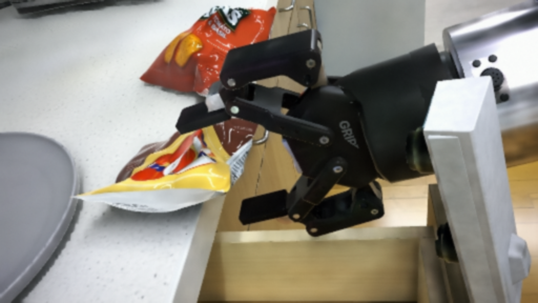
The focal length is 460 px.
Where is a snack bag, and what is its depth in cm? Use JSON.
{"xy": [171, 167], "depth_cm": 32.6}
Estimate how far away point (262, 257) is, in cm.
40.6
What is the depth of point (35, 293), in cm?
31.0
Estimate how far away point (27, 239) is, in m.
0.35
